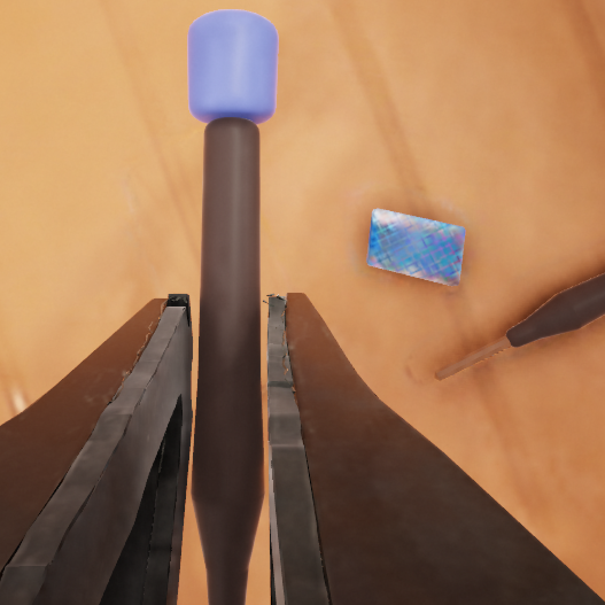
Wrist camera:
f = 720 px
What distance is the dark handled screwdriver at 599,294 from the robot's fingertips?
roughly 11.5 centimeters
